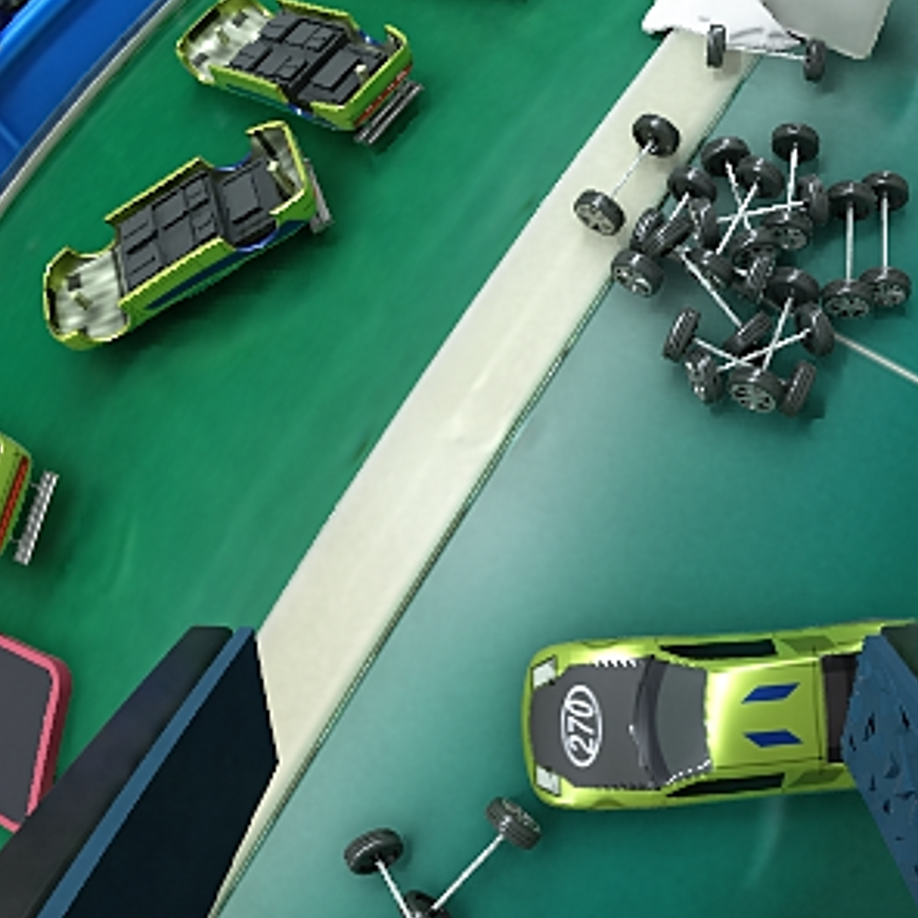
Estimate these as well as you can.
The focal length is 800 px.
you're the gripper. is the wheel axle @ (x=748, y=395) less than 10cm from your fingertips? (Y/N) N
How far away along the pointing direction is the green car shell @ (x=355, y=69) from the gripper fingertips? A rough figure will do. around 30cm
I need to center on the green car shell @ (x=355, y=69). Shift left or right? left
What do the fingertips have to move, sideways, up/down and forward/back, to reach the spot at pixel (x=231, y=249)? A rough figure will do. 13cm left, 5cm up, 24cm forward
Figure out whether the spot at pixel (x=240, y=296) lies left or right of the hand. left
